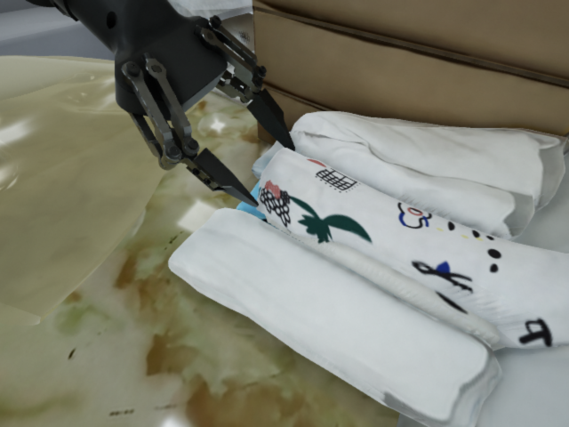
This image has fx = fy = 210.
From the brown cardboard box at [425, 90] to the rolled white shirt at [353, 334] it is 8.7 inches.
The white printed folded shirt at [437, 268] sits 5.1 inches from the camera.
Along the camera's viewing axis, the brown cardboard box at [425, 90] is 7.7 inches out.
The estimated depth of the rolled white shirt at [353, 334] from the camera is 5.8 inches.
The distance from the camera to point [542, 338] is 4.4 inches.
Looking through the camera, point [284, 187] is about 6.8 inches away.
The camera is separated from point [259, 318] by 6.5 inches.
